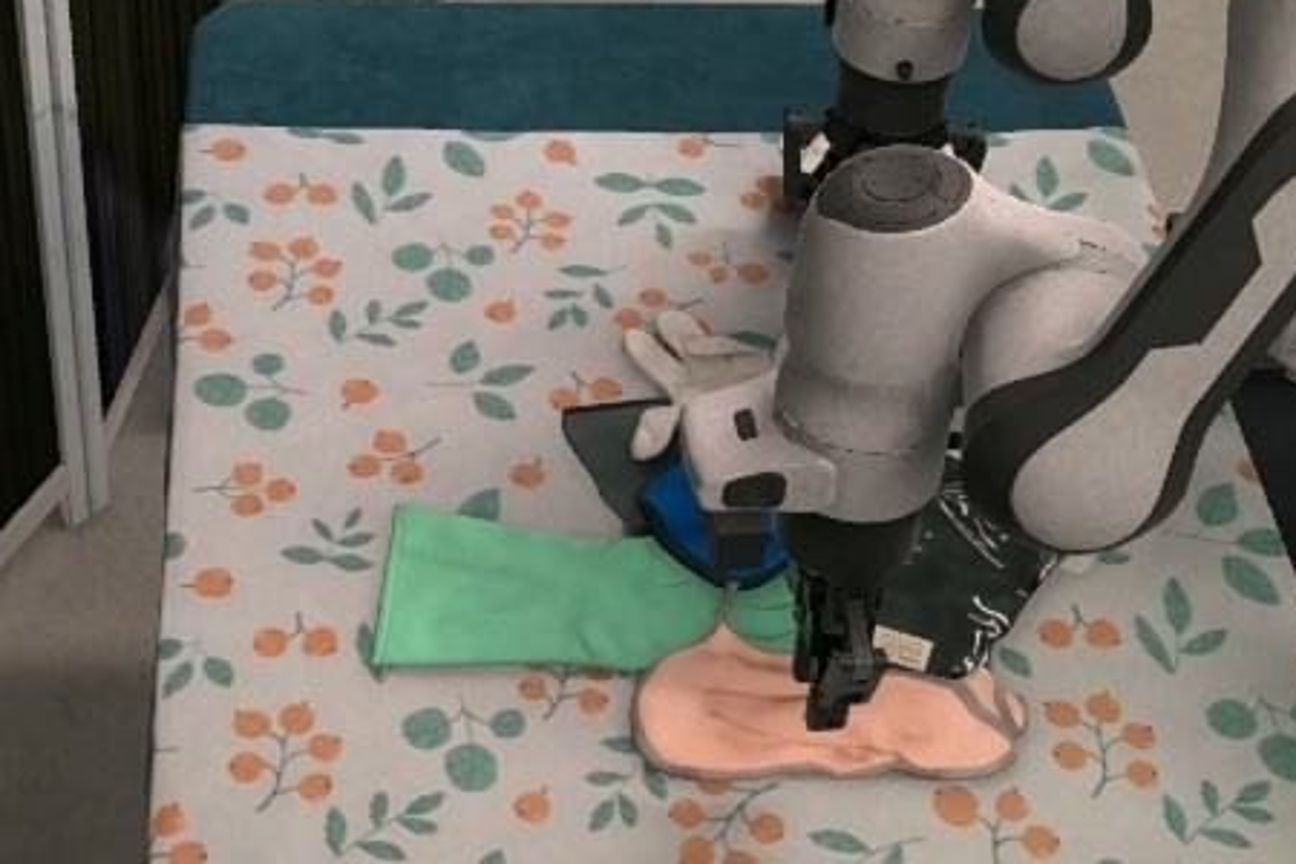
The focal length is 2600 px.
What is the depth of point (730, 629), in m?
1.531
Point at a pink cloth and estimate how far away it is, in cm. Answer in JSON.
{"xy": [681, 707], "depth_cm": 149.4}
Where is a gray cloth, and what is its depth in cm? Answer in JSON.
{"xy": [614, 427], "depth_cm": 167.8}
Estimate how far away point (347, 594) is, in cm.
155.6
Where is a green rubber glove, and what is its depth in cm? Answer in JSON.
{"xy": [491, 609], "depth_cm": 154.4}
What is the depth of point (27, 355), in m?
2.423
